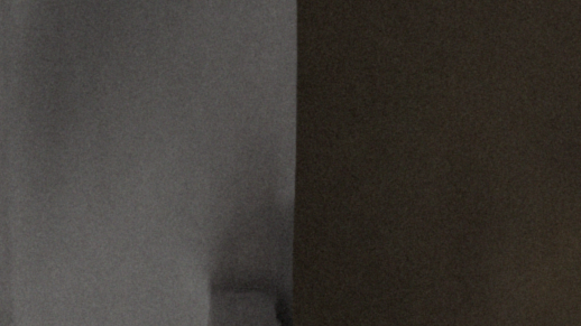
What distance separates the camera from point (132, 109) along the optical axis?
0.125 metres

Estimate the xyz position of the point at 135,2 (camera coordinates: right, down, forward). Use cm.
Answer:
(-2.4, -2.5, 12.5)

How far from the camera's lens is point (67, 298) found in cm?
14.6

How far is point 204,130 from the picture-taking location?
0.107 meters

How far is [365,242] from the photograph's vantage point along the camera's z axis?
254mm

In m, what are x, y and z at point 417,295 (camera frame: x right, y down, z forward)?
(0.039, 0.041, 0.256)

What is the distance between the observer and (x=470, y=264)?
10.12 inches

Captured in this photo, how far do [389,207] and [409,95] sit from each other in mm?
34

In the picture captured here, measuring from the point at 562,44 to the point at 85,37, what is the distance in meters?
0.164

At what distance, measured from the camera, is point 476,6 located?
0.252 m

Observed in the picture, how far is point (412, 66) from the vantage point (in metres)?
0.252

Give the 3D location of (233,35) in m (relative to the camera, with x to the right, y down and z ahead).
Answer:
(-0.007, -0.016, 0.104)

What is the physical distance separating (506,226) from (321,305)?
6.2 cm

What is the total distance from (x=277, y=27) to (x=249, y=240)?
1.01 inches

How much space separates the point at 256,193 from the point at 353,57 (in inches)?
6.22

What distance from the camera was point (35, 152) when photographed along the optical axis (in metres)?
0.162

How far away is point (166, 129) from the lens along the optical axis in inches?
4.58
